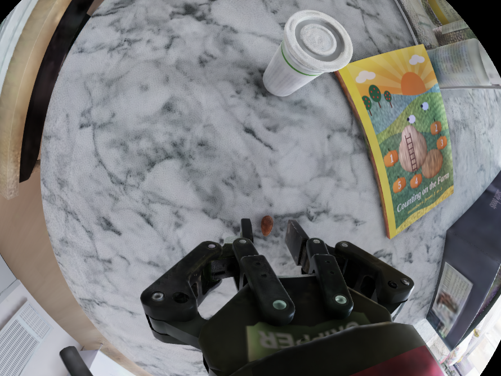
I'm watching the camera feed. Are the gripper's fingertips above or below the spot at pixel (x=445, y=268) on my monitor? Above.
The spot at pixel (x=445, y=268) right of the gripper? Yes.
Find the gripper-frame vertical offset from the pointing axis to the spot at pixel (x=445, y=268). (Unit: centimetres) 9.4cm down.
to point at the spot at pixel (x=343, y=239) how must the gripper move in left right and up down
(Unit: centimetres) 8.9cm to the right and 2.4cm down.
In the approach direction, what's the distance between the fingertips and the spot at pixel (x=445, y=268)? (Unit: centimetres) 0.6cm.
